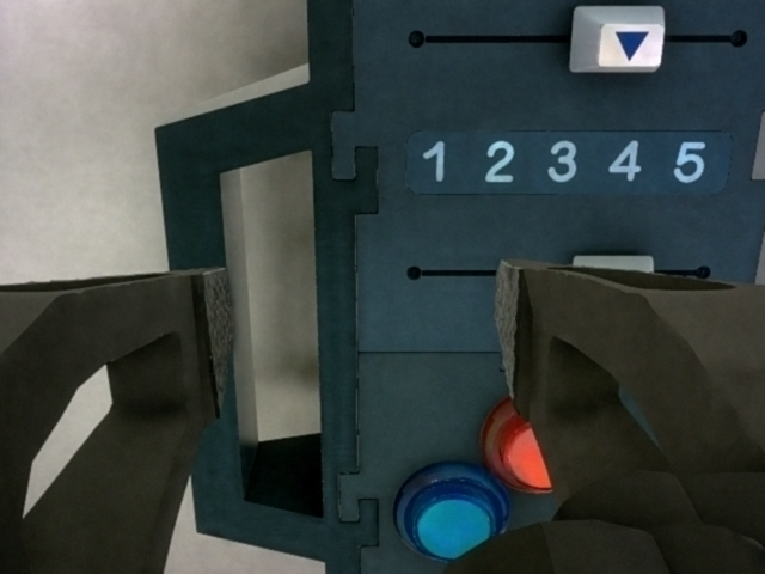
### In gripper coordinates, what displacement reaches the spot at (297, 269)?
1.1 in left, then 2.0 in down, then 5.9 in forward

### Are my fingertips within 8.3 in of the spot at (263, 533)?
yes

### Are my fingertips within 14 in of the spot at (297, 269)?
yes

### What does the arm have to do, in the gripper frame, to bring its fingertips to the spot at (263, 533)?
1.2 in left, then 3.9 in down, then 2.5 in forward

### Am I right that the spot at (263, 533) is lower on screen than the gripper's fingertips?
yes

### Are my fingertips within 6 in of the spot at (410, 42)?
yes

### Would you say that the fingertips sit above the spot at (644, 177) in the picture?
no

